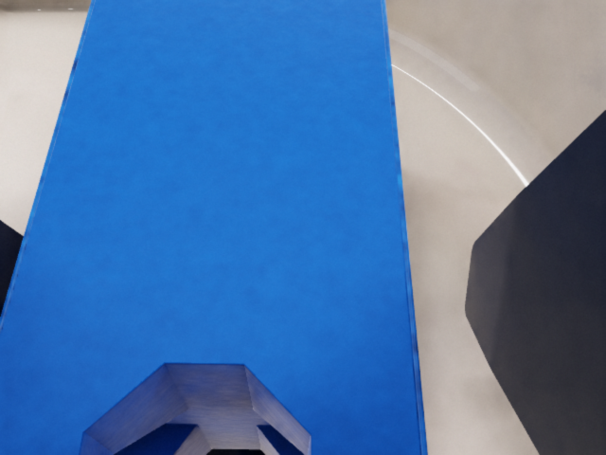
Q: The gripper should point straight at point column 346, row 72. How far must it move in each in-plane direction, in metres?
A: right by 0.013, then up by 0.028
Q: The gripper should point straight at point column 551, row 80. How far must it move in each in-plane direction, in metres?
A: right by 0.057, then up by 0.021
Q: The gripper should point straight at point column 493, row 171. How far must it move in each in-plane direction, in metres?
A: right by 0.049, then up by 0.001
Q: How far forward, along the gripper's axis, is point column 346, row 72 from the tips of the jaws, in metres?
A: 0.006
